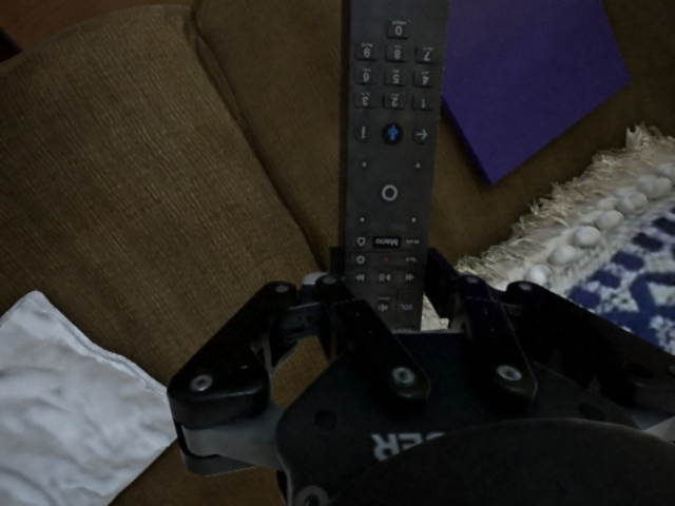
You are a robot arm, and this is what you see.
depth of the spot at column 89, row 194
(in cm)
25.7 cm
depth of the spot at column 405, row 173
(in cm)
14.9 cm
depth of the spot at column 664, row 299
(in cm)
20.6 cm
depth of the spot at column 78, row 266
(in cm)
26.6 cm
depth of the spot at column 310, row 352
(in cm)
32.7 cm
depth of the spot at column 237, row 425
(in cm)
7.5 cm
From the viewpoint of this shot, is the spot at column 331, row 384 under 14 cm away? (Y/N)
Y
